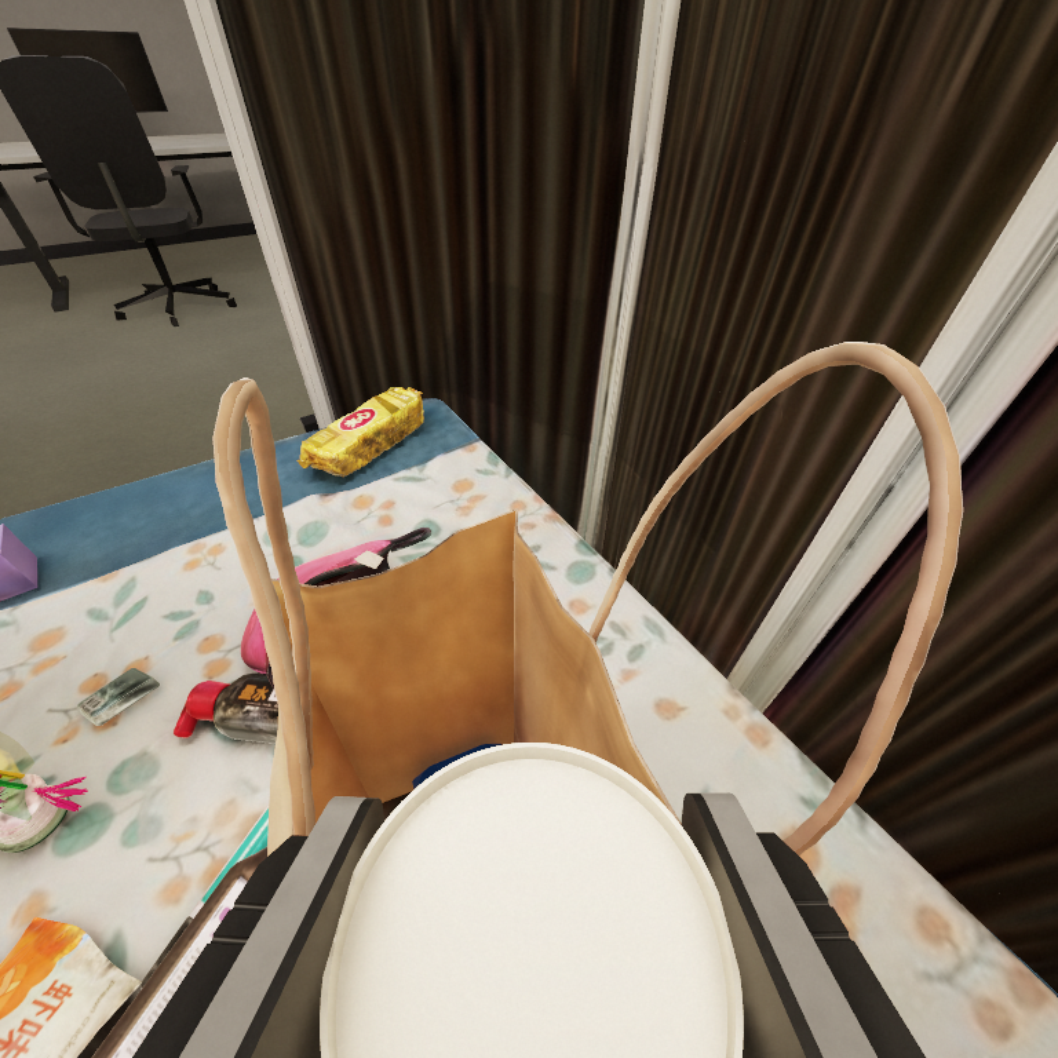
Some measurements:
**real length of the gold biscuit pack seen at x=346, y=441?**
around 0.171 m

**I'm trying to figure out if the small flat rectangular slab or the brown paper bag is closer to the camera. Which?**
It's the brown paper bag.

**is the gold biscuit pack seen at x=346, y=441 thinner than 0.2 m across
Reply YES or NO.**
YES

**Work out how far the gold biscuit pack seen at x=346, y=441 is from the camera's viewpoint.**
Approximately 0.606 m.

